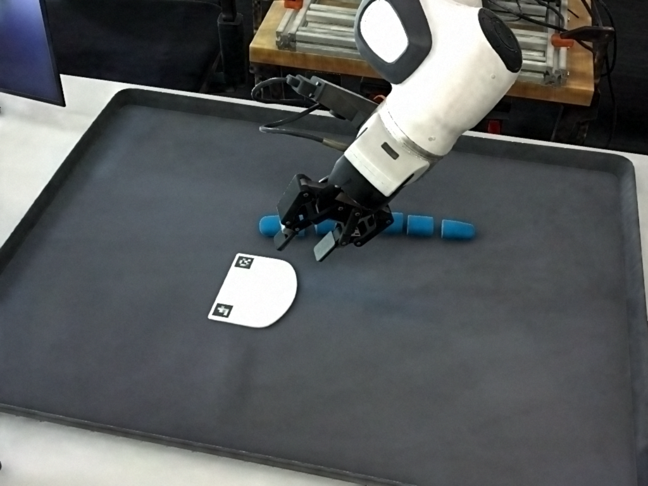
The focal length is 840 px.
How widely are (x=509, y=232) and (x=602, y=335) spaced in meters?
0.201

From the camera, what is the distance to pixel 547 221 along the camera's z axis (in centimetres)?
116.5

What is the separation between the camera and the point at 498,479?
864 millimetres

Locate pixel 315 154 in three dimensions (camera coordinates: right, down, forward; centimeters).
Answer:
(-1.3, -13.4, 126.9)

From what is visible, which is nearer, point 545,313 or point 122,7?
point 545,313

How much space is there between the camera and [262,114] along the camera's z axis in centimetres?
132.2

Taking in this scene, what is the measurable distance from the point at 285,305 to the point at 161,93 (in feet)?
1.605

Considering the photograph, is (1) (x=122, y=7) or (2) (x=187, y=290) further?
(1) (x=122, y=7)

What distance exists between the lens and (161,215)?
1158 millimetres

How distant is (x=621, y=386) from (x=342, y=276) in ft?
1.177

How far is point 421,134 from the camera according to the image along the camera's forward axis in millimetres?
853

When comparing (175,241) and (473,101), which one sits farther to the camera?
(175,241)

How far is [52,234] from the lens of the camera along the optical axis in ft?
3.691

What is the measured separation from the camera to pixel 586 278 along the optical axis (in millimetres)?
1084

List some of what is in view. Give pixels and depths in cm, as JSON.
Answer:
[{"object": "white flat plate", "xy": [255, 288], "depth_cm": 105.5}]

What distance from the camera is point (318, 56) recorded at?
59.22 inches

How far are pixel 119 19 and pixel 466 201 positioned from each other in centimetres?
119.1

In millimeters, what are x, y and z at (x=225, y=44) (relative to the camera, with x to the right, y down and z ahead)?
(-220, -444, 1882)
